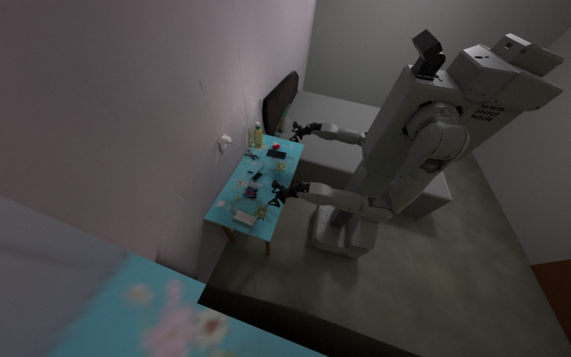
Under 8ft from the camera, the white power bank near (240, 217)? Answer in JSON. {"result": true}
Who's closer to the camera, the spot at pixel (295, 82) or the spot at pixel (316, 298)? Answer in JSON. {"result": "spot at pixel (316, 298)"}
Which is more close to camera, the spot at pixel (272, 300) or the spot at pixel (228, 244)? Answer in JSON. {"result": "spot at pixel (272, 300)"}
